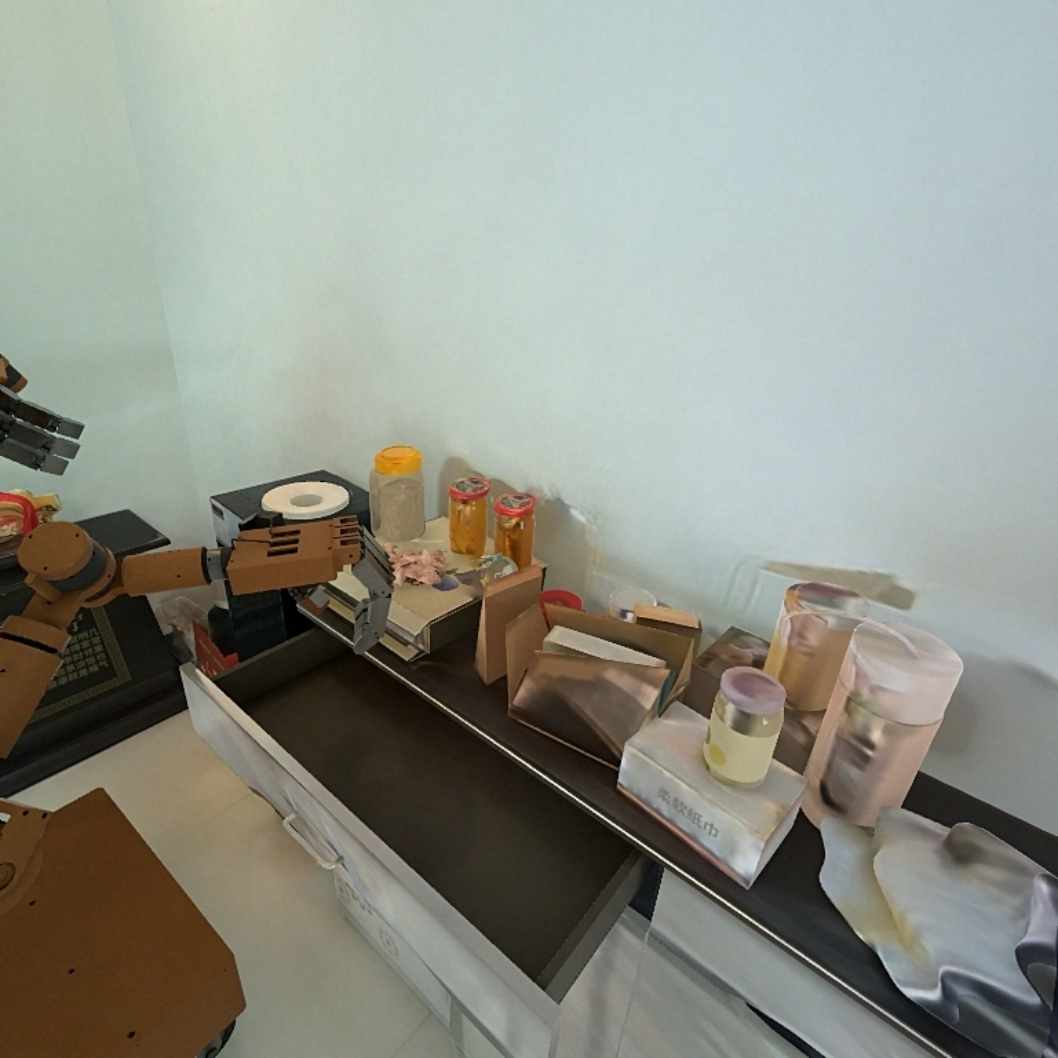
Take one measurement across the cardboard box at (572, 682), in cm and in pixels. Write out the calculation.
True size ≈ 22.0 cm
Edges: (507, 666), (667, 707)
Size in the image = √((667 - 507)² + (707 - 666)²) = 165 px
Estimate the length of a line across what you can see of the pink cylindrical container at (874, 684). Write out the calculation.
True size ≈ 20.6 cm
Edges: (866, 618), (890, 805)
Size in the image = √((890 - 866)² + (805 - 618)²) = 189 px
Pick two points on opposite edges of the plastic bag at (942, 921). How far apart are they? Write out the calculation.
True size ≈ 17.1 cm
Edges: (899, 987), (998, 838)
Size in the image = √((998 - 899)² + (987 - 838)²) = 179 px
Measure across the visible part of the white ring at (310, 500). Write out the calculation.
True size ≈ 17.7 cm
Edges: (261, 500), (348, 500)
Size in the image = 348 - 261 = 87 px
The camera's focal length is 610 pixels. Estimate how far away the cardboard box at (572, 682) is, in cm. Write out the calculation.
Distance from the camera = focal length · true size / size in the image = 610 · 22.0 / 165 = 81.3 cm
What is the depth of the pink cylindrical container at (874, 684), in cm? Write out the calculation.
Distance from the camera = focal length · true size / size in the image = 610 · 20.6 / 189 = 66.5 cm
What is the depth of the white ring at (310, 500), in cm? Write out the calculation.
Distance from the camera = focal length · true size / size in the image = 610 · 17.7 / 87 = 124.1 cm
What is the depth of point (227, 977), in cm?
108.2
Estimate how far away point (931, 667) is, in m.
0.617
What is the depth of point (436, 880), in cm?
75.7
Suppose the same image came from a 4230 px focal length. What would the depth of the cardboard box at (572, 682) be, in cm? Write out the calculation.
Distance from the camera = focal length · true size / size in the image = 4230 · 22.0 / 165 = 564.0 cm
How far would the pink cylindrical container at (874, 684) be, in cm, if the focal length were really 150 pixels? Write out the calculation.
Distance from the camera = focal length · true size / size in the image = 150 · 20.6 / 189 = 16.3 cm
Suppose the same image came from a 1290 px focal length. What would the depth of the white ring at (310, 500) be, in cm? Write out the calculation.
Distance from the camera = focal length · true size / size in the image = 1290 · 17.7 / 87 = 262.4 cm
